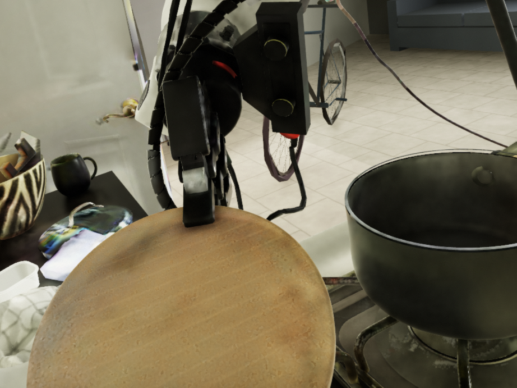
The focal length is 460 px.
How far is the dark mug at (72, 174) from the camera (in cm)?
137.0
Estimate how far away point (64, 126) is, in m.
1.579
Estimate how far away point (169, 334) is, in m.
0.264
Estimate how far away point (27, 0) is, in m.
1.442
